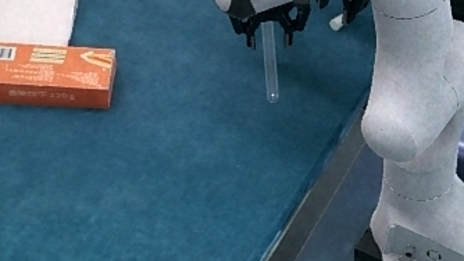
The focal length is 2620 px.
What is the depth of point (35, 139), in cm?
422.4
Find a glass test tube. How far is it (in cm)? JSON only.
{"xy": [272, 88], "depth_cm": 427.3}
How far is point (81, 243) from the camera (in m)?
4.083
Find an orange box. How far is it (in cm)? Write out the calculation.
Position in the image: (70, 88)
Edges: (41, 105), (45, 45)
Apparent size = sqrt((45 - 41)^2 + (105 - 45)^2) = 60 px
Actual size: about 9.9 cm
Depth = focal length * actual size / apparent size = 2620 * 9.9 / 60 = 432.3 cm
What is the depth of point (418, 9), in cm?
366.3
